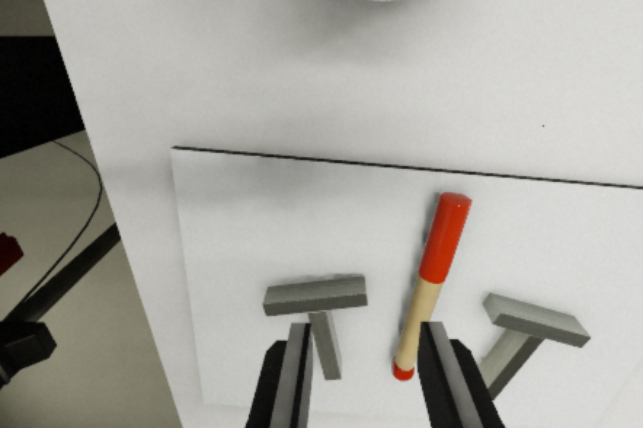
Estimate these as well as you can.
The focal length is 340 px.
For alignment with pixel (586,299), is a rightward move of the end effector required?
Yes.
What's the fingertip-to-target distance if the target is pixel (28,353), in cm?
Approx. 18.3cm.
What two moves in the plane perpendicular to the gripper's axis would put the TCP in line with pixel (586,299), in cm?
Right 14.2cm, down 4.6cm.
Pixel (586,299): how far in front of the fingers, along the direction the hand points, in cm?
Approx. 8.1cm.
